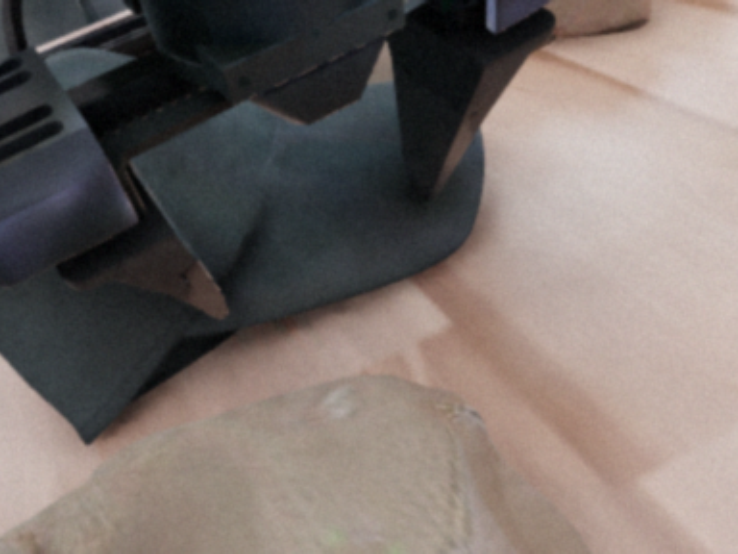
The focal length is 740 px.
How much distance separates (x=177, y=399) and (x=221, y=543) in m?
0.131

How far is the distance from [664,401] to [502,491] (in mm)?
74

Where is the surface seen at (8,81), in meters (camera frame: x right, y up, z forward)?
(-0.087, 0.047, 0.172)

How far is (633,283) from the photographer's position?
237 millimetres

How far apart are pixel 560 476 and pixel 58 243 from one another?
13.4cm

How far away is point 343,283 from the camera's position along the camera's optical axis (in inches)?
10.22

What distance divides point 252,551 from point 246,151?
0.603ft

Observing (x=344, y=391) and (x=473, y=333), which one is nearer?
(x=344, y=391)

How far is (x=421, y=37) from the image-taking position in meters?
0.221

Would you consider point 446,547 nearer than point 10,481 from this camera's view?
Yes

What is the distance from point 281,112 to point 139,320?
0.104m

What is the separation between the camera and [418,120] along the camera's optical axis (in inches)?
9.61

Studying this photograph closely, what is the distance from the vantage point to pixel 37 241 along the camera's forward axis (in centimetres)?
15.8

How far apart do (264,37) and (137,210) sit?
0.172 feet

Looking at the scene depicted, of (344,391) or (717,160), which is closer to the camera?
(344,391)

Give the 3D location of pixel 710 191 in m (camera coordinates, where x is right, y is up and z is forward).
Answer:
(0.118, 0.030, 0.263)

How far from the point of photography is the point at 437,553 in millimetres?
110

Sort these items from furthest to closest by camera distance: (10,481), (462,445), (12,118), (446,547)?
1. (10,481)
2. (12,118)
3. (462,445)
4. (446,547)

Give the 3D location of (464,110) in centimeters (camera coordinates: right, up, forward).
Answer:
(2.8, 4.9, 21.9)

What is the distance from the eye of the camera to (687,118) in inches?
11.91

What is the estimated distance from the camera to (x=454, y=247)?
26.9 centimetres

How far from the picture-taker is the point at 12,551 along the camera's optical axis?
0.458ft

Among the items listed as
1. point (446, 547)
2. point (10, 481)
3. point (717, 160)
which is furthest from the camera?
point (717, 160)
